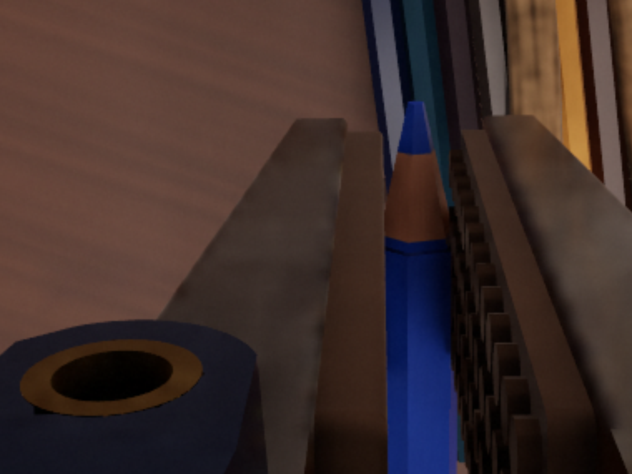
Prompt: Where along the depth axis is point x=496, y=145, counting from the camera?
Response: Along the camera's viewing axis, point x=496, y=145 is 89 millimetres out.

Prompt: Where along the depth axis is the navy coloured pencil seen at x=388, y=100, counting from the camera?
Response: Along the camera's viewing axis, the navy coloured pencil seen at x=388, y=100 is 236 millimetres out.

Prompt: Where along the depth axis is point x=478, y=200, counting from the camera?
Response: Along the camera's viewing axis, point x=478, y=200 is 81 millimetres out.

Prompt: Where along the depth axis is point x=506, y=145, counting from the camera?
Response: Along the camera's viewing axis, point x=506, y=145 is 88 millimetres out.

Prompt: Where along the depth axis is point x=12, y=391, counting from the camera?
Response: Along the camera's viewing axis, point x=12, y=391 is 39 millimetres out.

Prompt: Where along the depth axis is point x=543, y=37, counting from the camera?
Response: Along the camera's viewing axis, point x=543, y=37 is 222 millimetres out.

